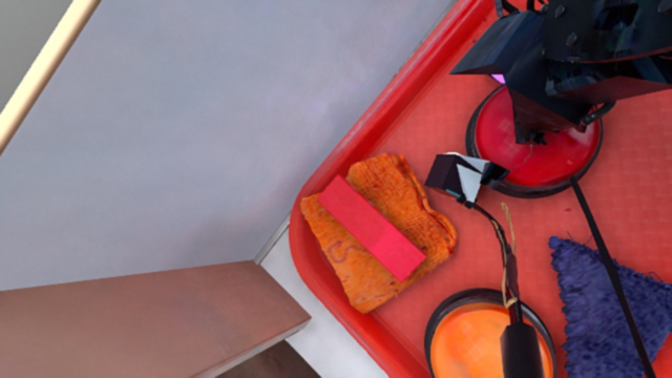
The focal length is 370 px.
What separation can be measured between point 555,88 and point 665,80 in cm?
3.4

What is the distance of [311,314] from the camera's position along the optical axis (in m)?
0.305

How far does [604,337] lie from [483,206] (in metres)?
0.105

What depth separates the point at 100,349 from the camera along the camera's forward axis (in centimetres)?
15.1

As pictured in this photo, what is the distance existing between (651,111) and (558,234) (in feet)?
0.319

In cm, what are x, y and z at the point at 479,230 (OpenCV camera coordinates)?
(10.2, 3.0, 26.2)

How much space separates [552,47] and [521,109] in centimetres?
3.2

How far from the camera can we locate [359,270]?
26.9 centimetres

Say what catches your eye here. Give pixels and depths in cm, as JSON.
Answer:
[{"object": "red block", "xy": [350, 209], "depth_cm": 25.8}]

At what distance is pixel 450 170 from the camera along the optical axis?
0.753 ft

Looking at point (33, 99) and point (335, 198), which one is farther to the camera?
point (335, 198)

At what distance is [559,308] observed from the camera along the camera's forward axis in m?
0.241

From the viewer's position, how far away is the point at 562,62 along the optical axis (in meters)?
0.147

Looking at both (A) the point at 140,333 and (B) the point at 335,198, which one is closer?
(A) the point at 140,333

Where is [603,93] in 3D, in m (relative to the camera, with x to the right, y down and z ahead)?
(0.105, -0.037, 0.144)

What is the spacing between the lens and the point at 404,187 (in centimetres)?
26.4

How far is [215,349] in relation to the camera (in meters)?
0.196

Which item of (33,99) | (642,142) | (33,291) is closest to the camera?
(33,99)
